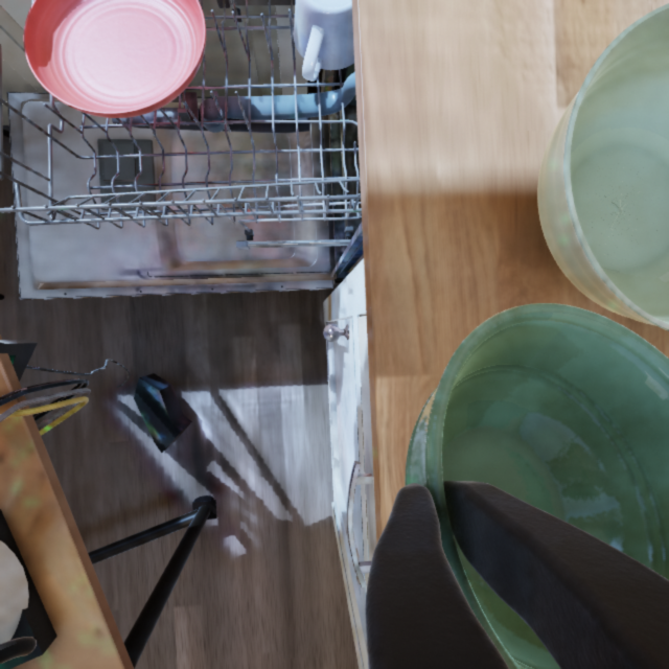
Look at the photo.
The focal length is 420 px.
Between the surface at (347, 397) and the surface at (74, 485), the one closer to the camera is the surface at (347, 397).
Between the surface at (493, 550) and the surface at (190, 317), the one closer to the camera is the surface at (493, 550).
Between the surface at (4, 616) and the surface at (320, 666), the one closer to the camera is the surface at (4, 616).
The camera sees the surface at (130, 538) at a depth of 1079 millimetres.
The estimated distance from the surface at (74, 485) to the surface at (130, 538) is 243 millimetres.
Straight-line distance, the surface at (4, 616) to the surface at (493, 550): 490 millimetres.
